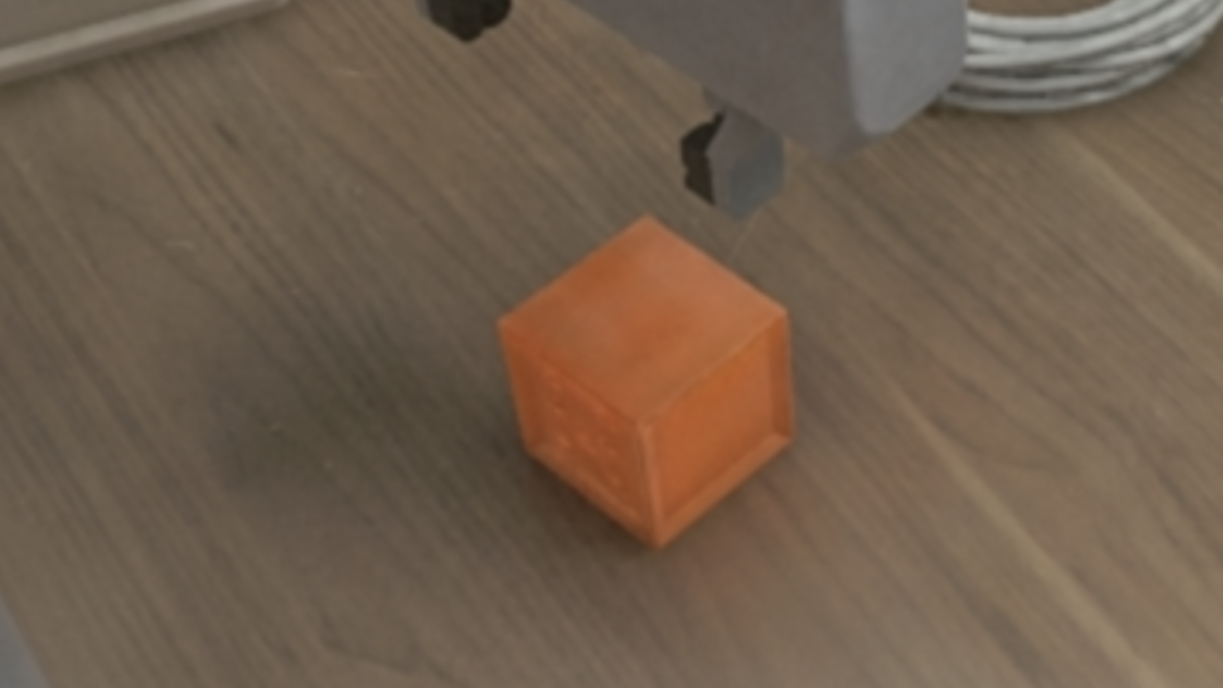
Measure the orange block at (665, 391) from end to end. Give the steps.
Actual size ≈ 7.4 cm
Edges: (567, 272), (741, 483)
Size in the image = √((741 − 567)² + (483 − 272)²) = 273 px
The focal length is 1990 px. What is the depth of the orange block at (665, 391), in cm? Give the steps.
Depth = focal length × actual size / size in the image = 1990 × 7.4 / 273 = 53.9 cm
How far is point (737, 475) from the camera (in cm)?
54.7
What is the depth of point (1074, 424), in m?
0.562
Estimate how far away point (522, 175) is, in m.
0.623
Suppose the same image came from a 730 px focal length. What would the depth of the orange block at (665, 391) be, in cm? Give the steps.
Depth = focal length × actual size / size in the image = 730 × 7.4 / 273 = 19.8 cm
